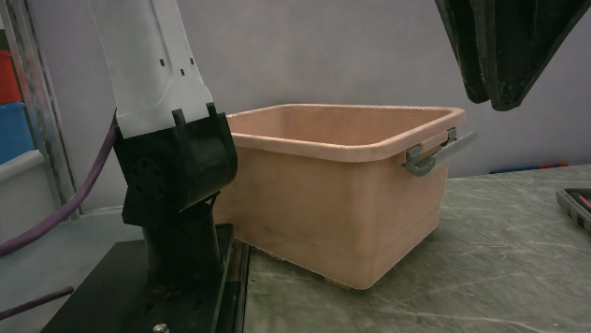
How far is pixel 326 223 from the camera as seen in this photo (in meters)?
0.324

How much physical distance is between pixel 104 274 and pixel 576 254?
0.476 meters

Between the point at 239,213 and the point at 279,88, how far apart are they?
0.258 m

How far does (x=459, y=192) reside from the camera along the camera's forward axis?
55.8 centimetres

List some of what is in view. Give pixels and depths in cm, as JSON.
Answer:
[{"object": "storage box", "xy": [283, 200], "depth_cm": 35.4}]

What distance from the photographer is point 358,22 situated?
0.576m

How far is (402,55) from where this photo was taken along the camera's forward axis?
0.595m

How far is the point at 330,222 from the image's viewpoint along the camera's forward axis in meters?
0.320

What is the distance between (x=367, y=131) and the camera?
492 millimetres

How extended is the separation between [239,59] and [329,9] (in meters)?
0.160

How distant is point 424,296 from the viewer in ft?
1.072

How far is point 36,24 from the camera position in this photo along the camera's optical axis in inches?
20.60

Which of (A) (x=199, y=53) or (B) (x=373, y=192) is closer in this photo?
(B) (x=373, y=192)

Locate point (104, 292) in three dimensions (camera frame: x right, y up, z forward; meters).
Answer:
(-0.173, -0.114, 0.330)

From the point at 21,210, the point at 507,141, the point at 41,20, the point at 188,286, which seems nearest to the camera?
the point at 188,286

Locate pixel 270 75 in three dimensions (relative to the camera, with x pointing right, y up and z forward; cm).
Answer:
(-4.0, 14.7, 58.8)

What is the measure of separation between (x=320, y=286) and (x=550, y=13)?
0.916ft

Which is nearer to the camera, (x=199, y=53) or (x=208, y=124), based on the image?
(x=208, y=124)
